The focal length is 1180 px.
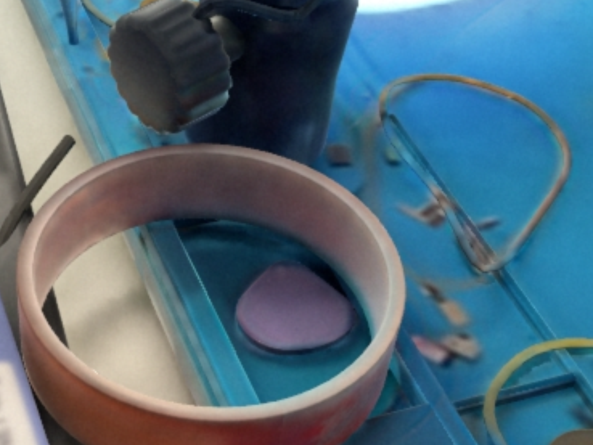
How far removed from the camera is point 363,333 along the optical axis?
11.29 inches

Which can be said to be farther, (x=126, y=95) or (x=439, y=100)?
(x=439, y=100)

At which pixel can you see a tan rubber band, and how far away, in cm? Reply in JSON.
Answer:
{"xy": [535, 217], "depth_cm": 32.2}

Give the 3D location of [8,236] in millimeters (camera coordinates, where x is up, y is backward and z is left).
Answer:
(-3, -297, 73)

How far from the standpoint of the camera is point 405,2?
1.299 ft

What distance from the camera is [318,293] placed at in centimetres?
29.1

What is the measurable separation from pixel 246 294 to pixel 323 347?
2.3 cm

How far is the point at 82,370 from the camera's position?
0.23m

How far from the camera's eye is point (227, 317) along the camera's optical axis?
285 mm

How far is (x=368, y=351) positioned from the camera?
245 mm

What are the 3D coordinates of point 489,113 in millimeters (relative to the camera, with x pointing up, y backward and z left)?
(32, -357, -56)

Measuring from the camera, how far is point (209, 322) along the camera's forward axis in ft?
0.90

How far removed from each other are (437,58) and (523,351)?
12.2 centimetres

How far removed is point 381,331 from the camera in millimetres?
249

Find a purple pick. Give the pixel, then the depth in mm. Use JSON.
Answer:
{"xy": [262, 314], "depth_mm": 284}

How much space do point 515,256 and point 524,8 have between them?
0.12 m

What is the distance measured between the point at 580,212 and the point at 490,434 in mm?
88
